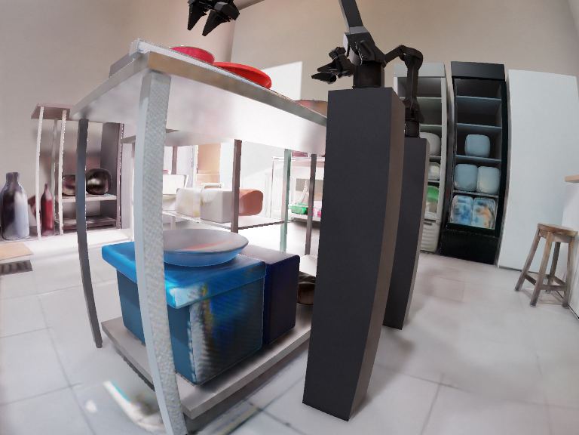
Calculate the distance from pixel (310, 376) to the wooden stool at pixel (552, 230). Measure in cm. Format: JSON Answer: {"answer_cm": 160.3}
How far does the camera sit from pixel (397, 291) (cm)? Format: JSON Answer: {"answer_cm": 111.3}
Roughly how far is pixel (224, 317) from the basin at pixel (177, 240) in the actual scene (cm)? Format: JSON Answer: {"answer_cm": 24.1}
